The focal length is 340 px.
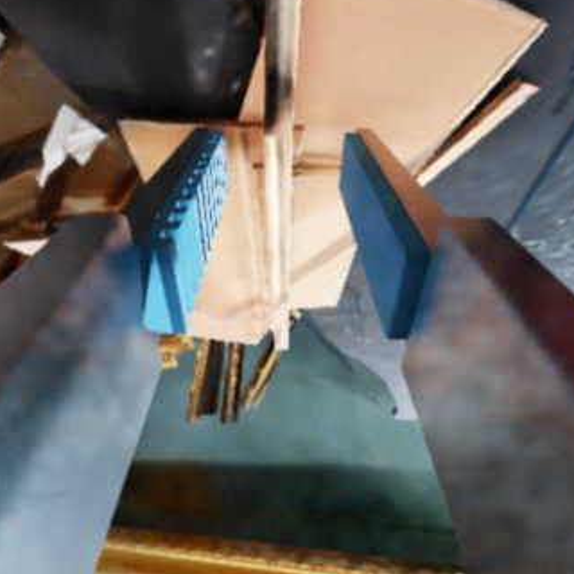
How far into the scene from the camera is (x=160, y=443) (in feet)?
2.547

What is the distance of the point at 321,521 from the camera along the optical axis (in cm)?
61.9

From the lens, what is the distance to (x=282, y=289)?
0.170 meters

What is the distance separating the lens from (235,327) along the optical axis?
24.0 centimetres

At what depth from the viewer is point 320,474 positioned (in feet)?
2.100

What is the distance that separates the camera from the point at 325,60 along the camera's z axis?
7.4cm

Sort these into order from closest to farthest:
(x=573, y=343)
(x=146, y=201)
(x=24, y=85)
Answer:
1. (x=573, y=343)
2. (x=146, y=201)
3. (x=24, y=85)

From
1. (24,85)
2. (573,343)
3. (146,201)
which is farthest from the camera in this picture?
(24,85)

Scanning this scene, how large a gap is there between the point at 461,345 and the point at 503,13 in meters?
0.080

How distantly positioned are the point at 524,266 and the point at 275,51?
62mm

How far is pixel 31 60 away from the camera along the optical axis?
503 mm

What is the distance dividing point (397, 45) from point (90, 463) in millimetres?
94

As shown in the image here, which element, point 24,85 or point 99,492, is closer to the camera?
point 99,492

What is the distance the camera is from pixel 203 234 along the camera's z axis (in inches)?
2.38

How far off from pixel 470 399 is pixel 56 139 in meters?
0.305

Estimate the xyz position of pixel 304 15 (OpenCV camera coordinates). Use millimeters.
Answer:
(4, -64, 64)

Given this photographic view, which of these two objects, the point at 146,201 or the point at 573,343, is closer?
the point at 573,343

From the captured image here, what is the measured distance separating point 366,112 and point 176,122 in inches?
2.16

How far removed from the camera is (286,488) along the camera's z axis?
65.4cm

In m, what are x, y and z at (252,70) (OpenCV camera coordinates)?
(-0.009, -0.059, 0.078)

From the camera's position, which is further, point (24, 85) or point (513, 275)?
point (24, 85)

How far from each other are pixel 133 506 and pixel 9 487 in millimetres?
844

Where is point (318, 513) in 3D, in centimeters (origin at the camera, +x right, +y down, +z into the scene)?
(4.6, 30.1, 62.4)
